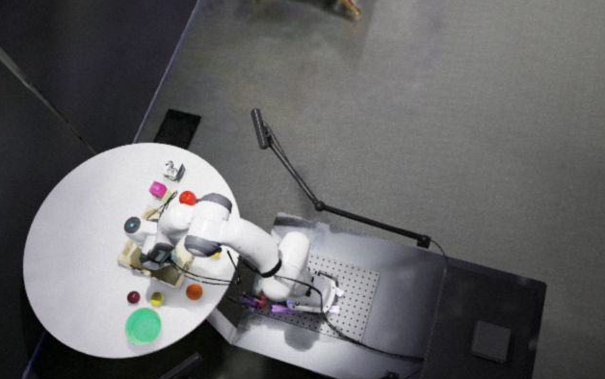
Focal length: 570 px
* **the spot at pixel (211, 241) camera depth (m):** 1.79
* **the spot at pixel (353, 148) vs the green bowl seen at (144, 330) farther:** spot at pixel (353, 148)
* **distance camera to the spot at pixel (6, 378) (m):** 2.95
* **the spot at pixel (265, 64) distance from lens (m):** 3.78
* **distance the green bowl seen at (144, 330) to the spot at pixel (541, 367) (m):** 1.96
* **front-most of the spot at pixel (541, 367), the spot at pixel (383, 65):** spot at pixel (541, 367)
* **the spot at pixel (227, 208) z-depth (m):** 1.86
